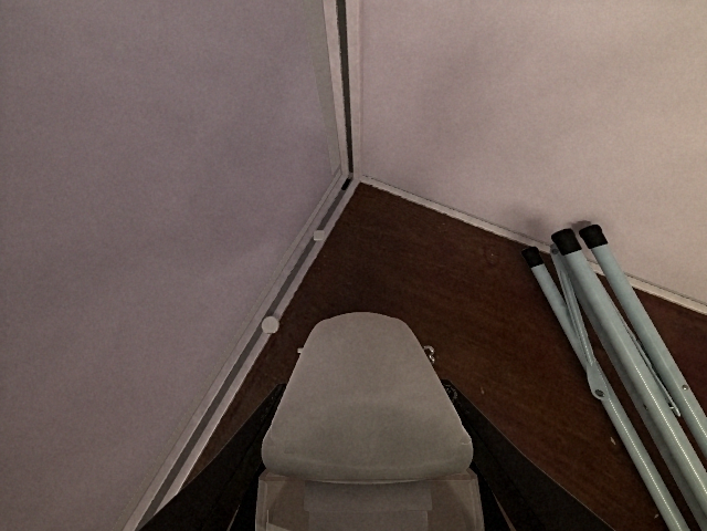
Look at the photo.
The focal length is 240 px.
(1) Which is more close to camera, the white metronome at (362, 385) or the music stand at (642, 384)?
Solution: the white metronome
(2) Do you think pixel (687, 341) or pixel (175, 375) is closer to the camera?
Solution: The nearer one is pixel (175, 375).
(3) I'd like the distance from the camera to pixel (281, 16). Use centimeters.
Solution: I'd say 15.1 cm.
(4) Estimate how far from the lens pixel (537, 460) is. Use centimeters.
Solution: I'd estimate 23.3 cm.
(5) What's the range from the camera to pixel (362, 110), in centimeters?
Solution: Approximately 25.2 cm.
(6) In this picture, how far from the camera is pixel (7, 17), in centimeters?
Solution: Maybe 7.0 cm.
